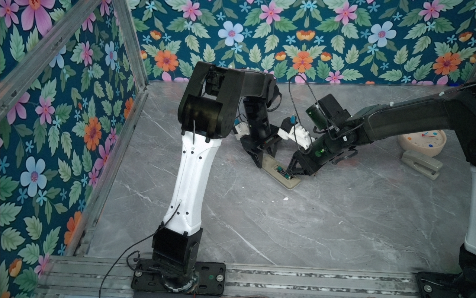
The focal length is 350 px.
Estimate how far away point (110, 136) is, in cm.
114.7
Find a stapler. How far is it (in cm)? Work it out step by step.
Location: (418, 160)
Edges: (417, 170), (426, 154)
Span in pixels = √((426 − 417)² + (170 − 154)²) = 18 px
Real span ≈ 5.1 cm
Depth = focal length × real span ÷ span in pixels = 350 × 5.1 ÷ 18 = 99.2 cm
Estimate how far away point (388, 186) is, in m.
0.952
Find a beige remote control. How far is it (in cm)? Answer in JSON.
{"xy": [269, 167], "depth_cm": 98.7}
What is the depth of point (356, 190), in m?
0.946
